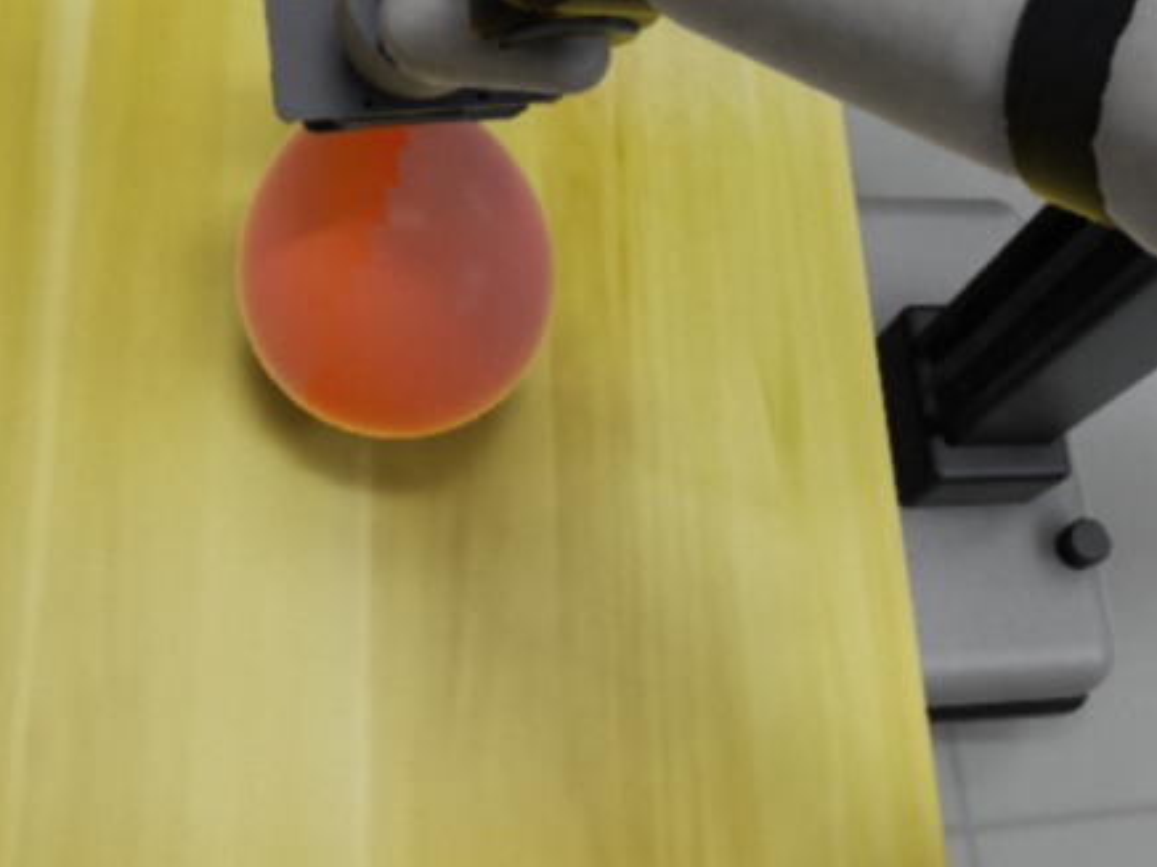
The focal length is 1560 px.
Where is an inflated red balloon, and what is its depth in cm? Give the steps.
Location: (423, 295)
Edges: (236, 281), (557, 276)
Size in the image = √((557 − 236)² + (281 − 276)²) = 321 px
Actual size ≈ 12.8 cm
Distance from the camera = focal length × actual size ÷ size in the image = 1560 × 12.8 ÷ 321 = 62.2 cm
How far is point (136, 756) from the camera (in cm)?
62.1
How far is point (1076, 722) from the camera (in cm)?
149.5
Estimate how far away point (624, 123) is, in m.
0.79
